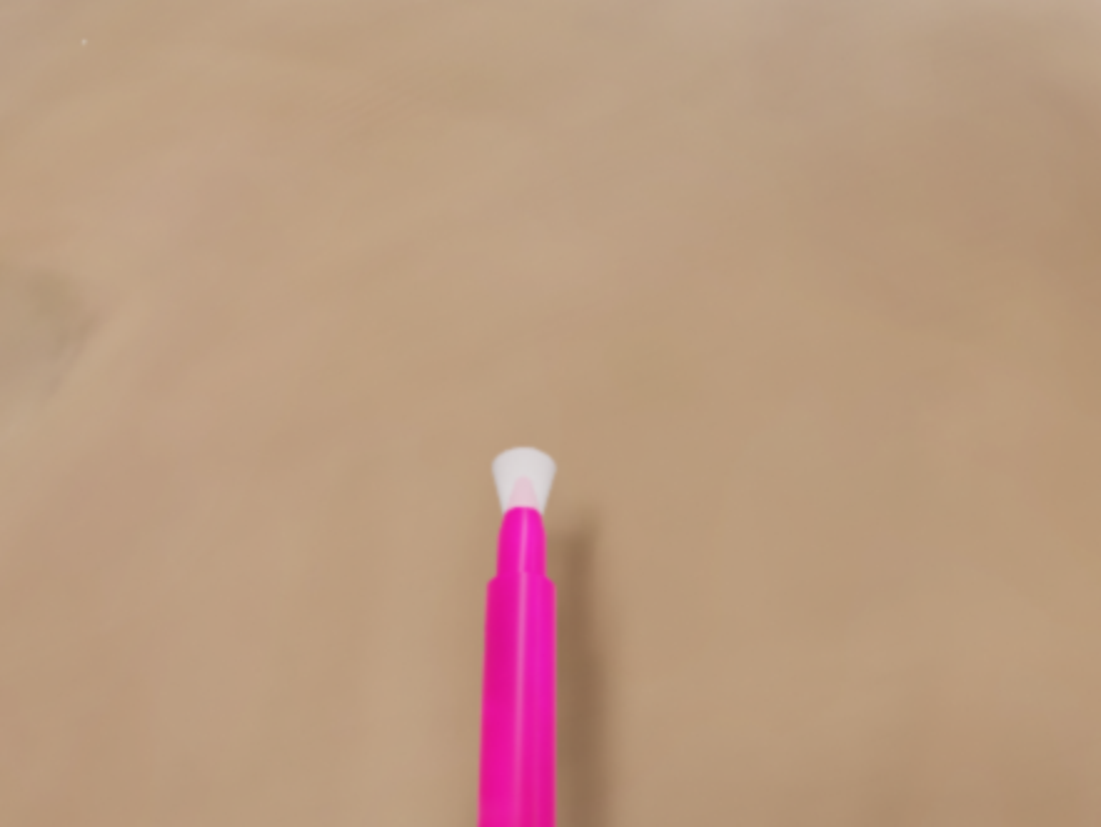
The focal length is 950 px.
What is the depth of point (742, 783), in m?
0.227
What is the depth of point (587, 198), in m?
0.337
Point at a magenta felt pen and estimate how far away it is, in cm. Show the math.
Location: (528, 730)
Edge pixels: (479, 748), (556, 748)
Span in the image = 556 − 479 = 77 px
Actual span ≈ 1.5 cm
Distance from the camera = focal length × actual span / span in the image = 950 × 1.5 / 77 = 18.5 cm
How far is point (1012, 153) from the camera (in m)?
0.363
